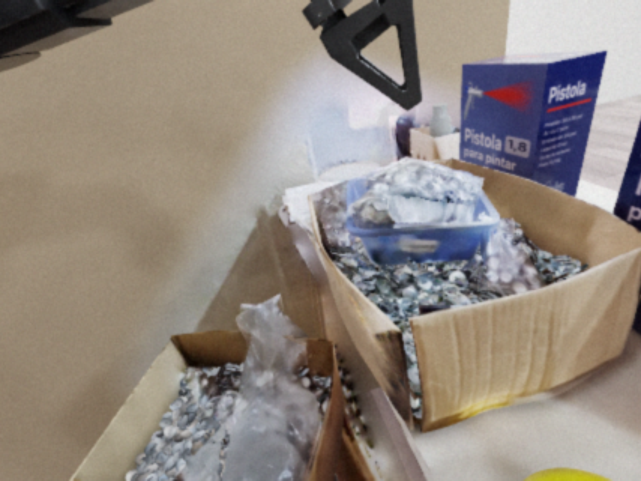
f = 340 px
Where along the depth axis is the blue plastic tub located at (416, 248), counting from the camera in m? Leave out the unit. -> 0.406
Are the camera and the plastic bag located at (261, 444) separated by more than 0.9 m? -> no
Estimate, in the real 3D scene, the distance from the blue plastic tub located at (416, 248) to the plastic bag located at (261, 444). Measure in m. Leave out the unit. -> 0.311
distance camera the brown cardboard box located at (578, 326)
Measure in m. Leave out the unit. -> 0.282
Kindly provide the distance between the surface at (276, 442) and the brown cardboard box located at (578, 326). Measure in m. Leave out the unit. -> 0.359
